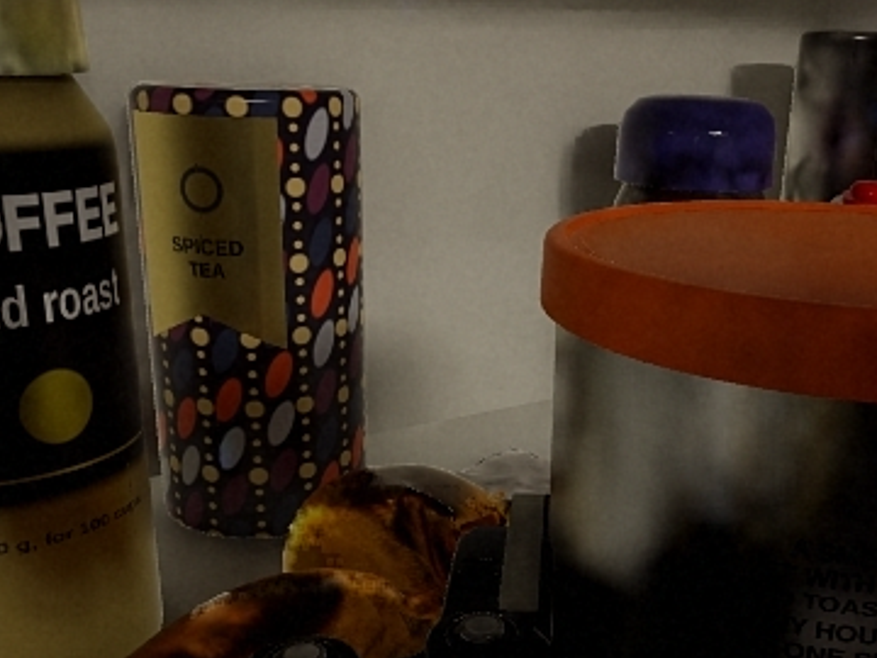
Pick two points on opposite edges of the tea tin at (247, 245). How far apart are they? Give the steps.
True span ≈ 15.0 cm
Opposite edges: (242, 80), (256, 538)
Span in the image = √((256 − 242)² + (538 − 80)²) = 458 px
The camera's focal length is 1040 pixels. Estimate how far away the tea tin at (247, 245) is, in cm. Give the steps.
Depth = focal length × true span / span in the image = 1040 × 15.0 / 458 = 34.1 cm
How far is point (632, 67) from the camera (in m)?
0.49
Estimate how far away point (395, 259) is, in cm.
44.7
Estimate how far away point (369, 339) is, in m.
0.45
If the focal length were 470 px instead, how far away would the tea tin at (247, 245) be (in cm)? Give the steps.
Depth = focal length × true span / span in the image = 470 × 15.0 / 458 = 15.4 cm
